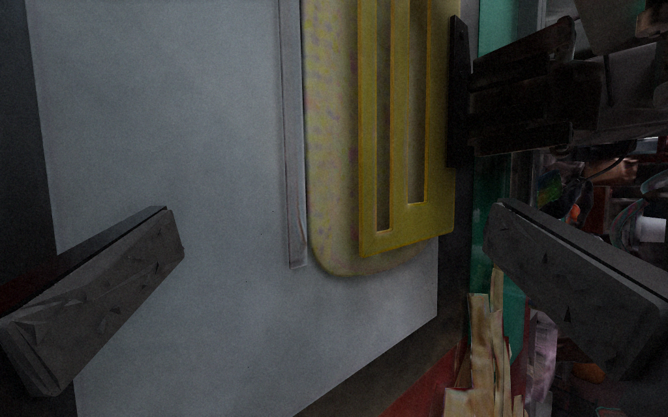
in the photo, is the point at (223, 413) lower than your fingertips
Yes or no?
Yes.
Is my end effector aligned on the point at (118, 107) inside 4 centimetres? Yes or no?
No.
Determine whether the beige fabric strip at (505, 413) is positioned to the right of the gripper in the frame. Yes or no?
Yes.
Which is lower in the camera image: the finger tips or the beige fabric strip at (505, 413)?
The beige fabric strip at (505, 413).
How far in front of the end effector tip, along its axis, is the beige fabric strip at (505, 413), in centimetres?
12.1
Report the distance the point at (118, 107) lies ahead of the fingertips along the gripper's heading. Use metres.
0.050
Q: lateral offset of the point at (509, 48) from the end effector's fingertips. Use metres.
0.151 to the right
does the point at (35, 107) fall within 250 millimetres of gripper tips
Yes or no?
Yes.
